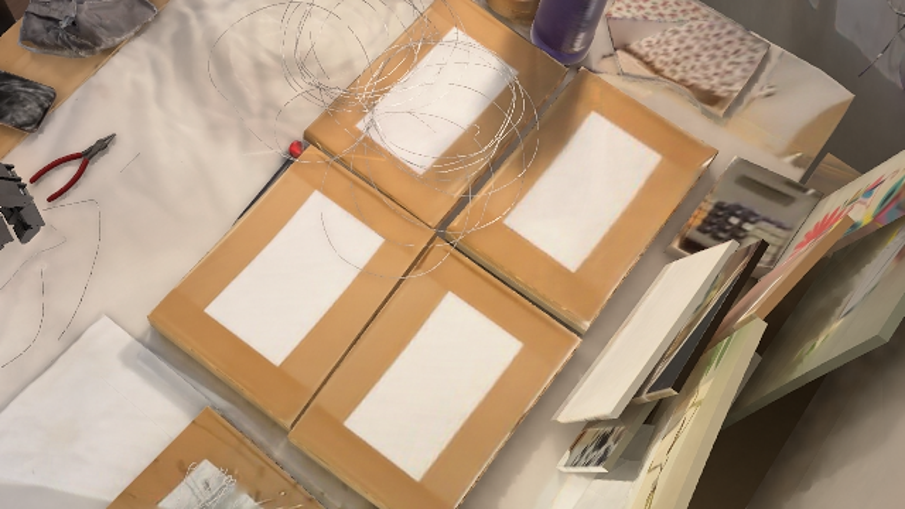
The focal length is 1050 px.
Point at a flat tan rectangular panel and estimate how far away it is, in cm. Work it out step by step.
Pixel: (424, 410)
Opposite edges: (357, 491), (509, 288)
Size in the image = √((509 - 357)² + (491 - 288)²) = 254 px
Physical size ≈ 34.1 cm
Distance = focal length · physical size / size in the image = 1050 · 34.1 / 254 = 141.0 cm
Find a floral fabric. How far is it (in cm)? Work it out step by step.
Pixel: (644, 40)
Opposite edges: (605, 14), (750, 78)
Size in the image = √((750 - 605)² + (78 - 14)²) = 158 px
Physical size ≈ 24.9 cm
Distance = focal length · physical size / size in the image = 1050 · 24.9 / 158 = 165.5 cm
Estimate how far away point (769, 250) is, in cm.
150.4
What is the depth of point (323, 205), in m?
1.47
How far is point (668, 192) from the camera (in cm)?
152.0
